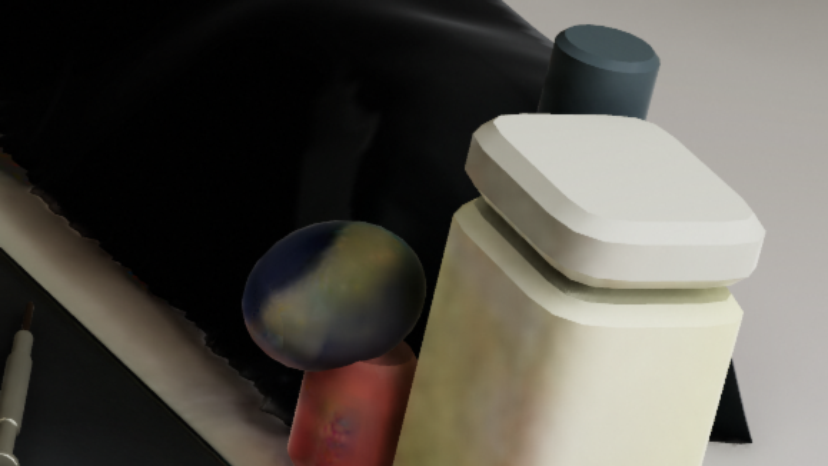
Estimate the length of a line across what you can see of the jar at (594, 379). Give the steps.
Real size ≈ 5.6 cm
Opposite edges: (423, 338), (716, 409)
Size in the image = √((716 − 423)² + (409 − 338)²) = 301 px
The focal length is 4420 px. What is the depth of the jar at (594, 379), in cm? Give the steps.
Distance = focal length × real size / size in the image = 4420 × 5.6 / 301 = 82.2 cm
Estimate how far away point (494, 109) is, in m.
0.882
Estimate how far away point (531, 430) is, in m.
0.774
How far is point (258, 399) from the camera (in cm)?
85.6
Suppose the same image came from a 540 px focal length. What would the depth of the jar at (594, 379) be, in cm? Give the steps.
Distance = focal length × real size / size in the image = 540 × 5.6 / 301 = 10.0 cm
